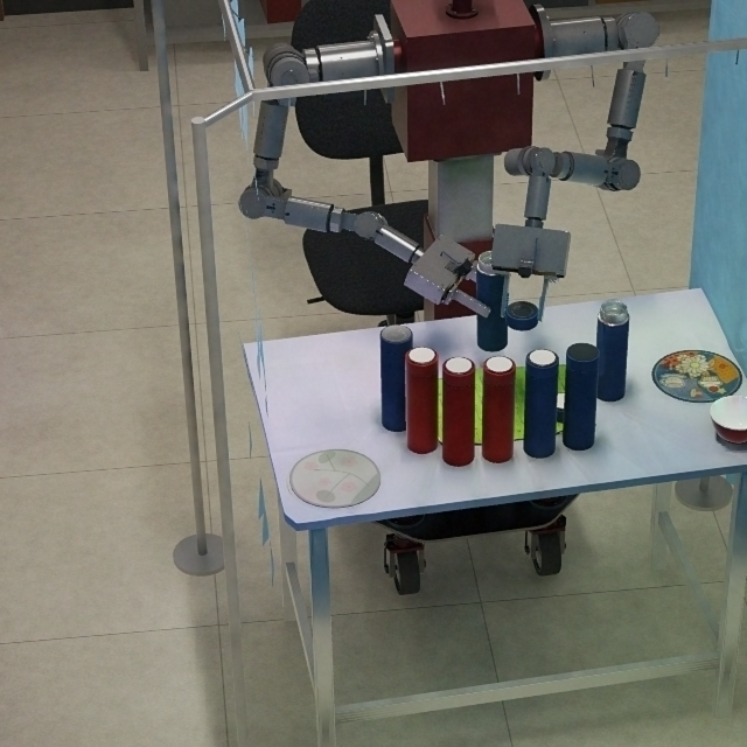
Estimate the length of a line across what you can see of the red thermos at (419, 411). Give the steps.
Real size ≈ 6.3 cm
Edges: (406, 411), (438, 411)
Apparent size = 438 - 406 = 32 px
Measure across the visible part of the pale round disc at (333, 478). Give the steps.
Real size ≈ 17.5 cm
Edges: (289, 478), (380, 478)
Apparent size = 380 - 289 = 91 px
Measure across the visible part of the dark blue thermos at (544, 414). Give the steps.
Real size ≈ 6.2 cm
Edges: (524, 414), (556, 415)
Apparent size = √((556 - 524)² + (415 - 414)²) = 32 px
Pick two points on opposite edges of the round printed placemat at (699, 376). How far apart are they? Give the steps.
Real size ≈ 18.4 cm
Edges: (651, 376), (742, 376)
Apparent size = 742 - 651 = 91 px
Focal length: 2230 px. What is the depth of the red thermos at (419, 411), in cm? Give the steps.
Distance = focal length · real size / apparent size = 2230 · 6.3 / 32 = 439.0 cm
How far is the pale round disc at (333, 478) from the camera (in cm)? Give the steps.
Distance = focal length · real size / apparent size = 2230 · 17.5 / 91 = 428.8 cm
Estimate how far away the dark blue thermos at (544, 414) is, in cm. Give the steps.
Distance = focal length · real size / apparent size = 2230 · 6.2 / 32 = 432.1 cm
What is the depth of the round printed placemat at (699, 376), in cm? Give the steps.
Distance = focal length · real size / apparent size = 2230 · 18.4 / 91 = 450.9 cm
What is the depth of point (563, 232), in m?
4.31
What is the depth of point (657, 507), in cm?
507.4
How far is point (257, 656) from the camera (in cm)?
498.0
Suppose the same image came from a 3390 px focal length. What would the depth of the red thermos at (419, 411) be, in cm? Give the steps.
Distance = focal length · real size / apparent size = 3390 · 6.3 / 32 = 667.4 cm
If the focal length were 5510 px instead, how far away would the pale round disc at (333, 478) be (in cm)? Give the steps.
Distance = focal length · real size / apparent size = 5510 · 17.5 / 91 = 1059.6 cm
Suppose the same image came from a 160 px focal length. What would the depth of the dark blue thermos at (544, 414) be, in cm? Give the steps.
Distance = focal length · real size / apparent size = 160 · 6.2 / 32 = 31.0 cm
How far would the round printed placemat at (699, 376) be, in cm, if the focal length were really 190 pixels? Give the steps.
Distance = focal length · real size / apparent size = 190 · 18.4 / 91 = 38.4 cm
